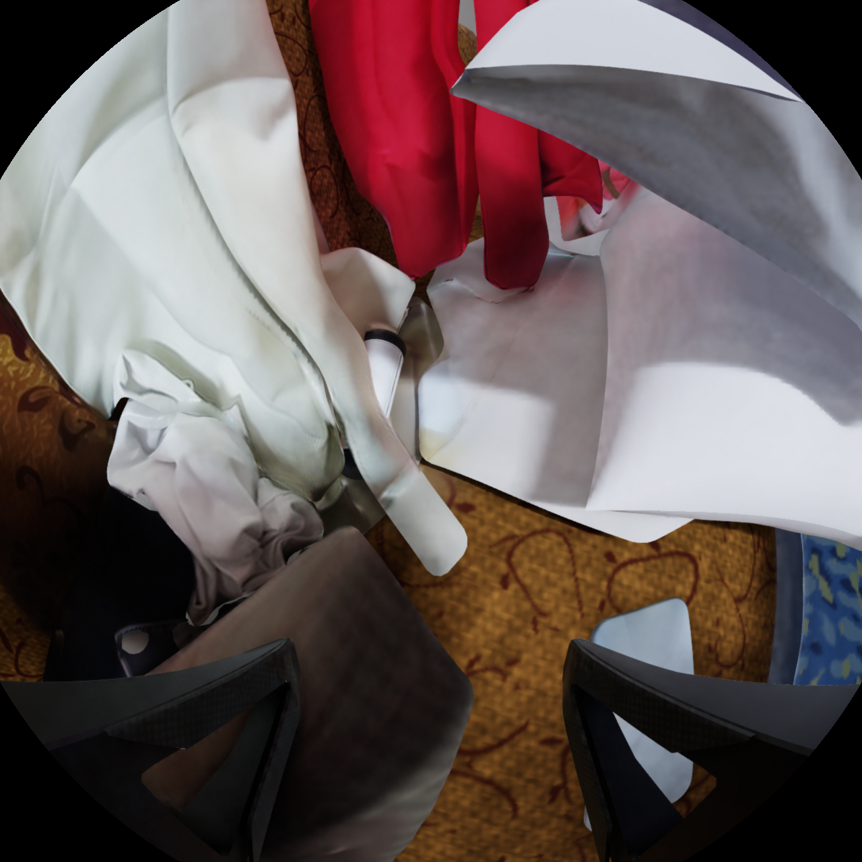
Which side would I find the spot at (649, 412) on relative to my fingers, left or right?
Right.
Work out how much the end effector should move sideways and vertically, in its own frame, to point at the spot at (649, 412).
Right by 9.9cm / up by 6.4cm.
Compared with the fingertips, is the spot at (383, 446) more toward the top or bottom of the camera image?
Top.
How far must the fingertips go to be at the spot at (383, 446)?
12.8cm.
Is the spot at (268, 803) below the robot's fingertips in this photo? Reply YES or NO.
YES.
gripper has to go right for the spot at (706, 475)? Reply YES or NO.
YES.
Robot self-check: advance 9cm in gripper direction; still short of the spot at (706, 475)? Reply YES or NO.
NO.
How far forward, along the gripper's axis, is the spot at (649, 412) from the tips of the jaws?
6.6cm.
